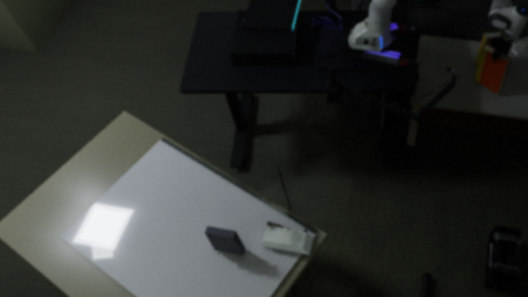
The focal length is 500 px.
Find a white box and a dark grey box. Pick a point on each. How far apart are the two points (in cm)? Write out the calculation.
White box: at (301, 243), depth ≈ 196.4 cm
Dark grey box: at (228, 236), depth ≈ 187.7 cm
Difference across the image ≈ 27.0 cm
Depth difference = 196.4 - 187.7 = 8.7 cm
Total distance = √(difference across the image² + depth difference²) = √(27.0² + 8.7²) = 28.4 cm
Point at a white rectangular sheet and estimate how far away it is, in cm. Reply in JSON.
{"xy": [147, 243], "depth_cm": 205.2}
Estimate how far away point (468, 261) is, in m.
2.74
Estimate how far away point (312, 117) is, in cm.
335.8
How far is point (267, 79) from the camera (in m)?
2.56
